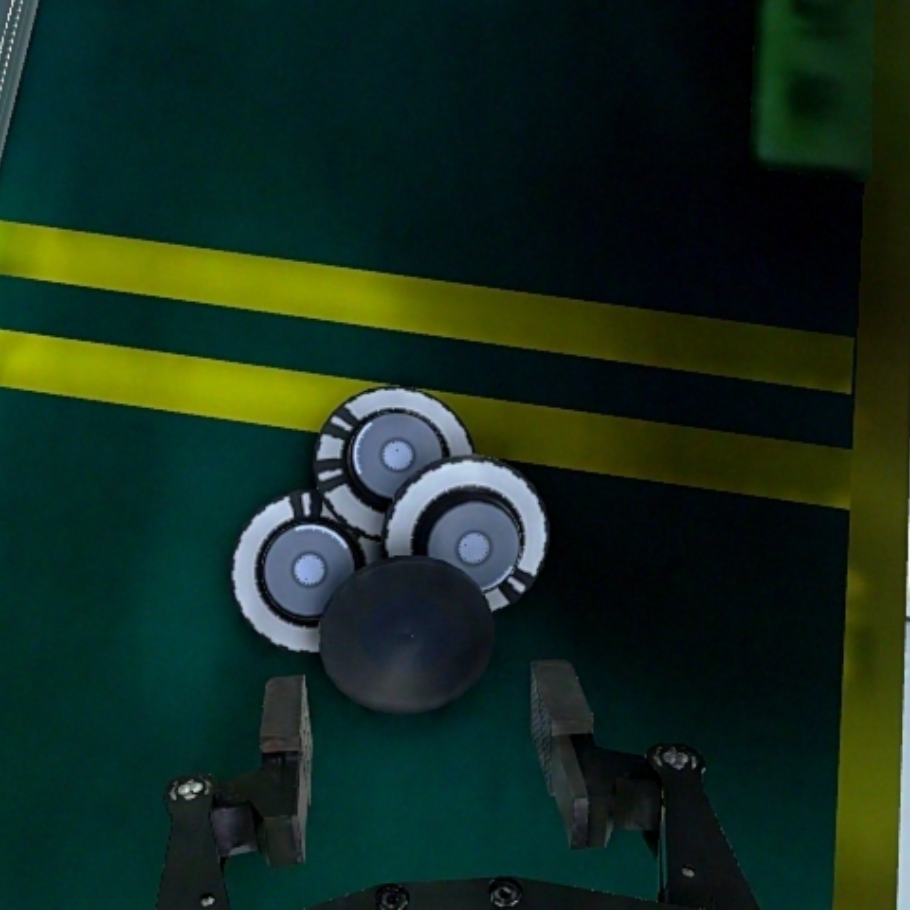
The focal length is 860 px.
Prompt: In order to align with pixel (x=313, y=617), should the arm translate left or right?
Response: left

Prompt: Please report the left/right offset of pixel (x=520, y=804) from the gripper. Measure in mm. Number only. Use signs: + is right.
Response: 27

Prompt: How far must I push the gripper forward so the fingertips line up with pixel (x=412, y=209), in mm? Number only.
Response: 101

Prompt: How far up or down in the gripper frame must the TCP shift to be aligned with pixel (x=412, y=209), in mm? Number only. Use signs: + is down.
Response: -86

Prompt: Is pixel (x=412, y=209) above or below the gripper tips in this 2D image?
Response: above

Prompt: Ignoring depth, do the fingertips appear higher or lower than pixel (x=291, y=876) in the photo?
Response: higher

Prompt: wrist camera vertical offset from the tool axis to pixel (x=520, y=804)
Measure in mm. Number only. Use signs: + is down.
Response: 39

